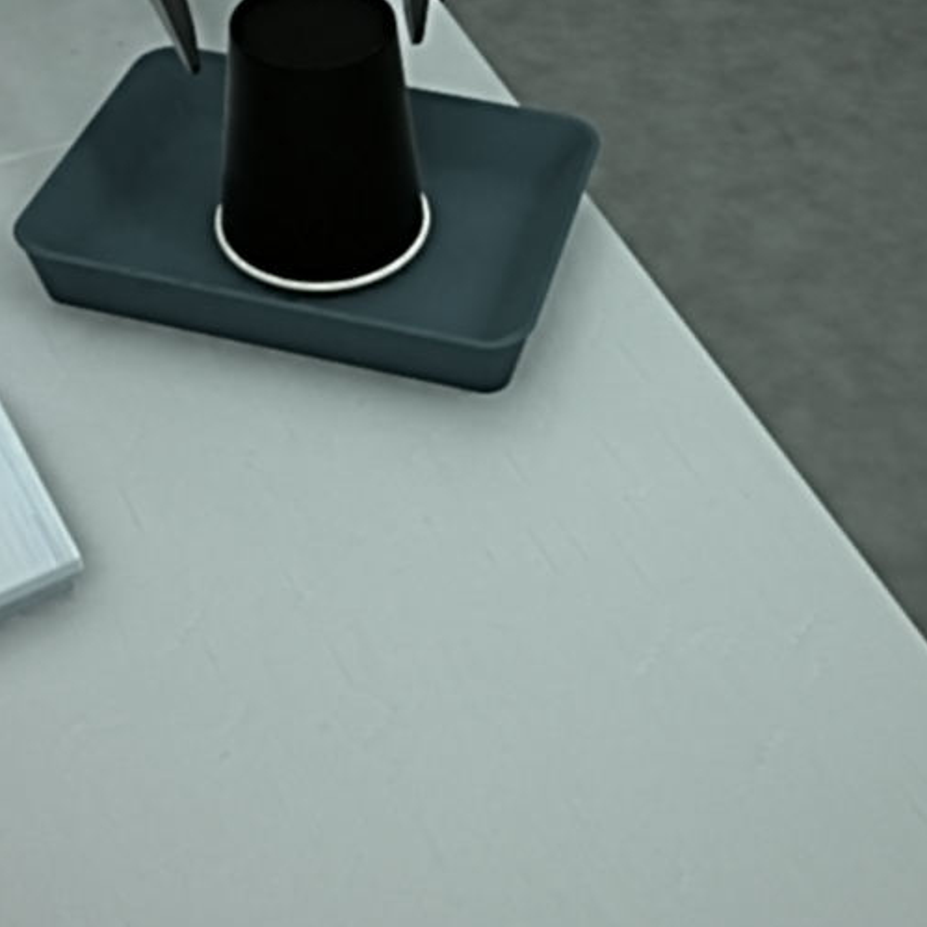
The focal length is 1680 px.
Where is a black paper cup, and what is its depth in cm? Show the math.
Location: (335, 86)
Edge pixels: (222, 133), (414, 133)
Span in the image = 414 - 222 = 192 px
Real span ≈ 7.4 cm
Distance from the camera = focal length × real span / span in the image = 1680 × 7.4 / 192 = 64.8 cm
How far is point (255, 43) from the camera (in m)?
0.631
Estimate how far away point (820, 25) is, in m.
2.176
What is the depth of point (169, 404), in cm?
64.0
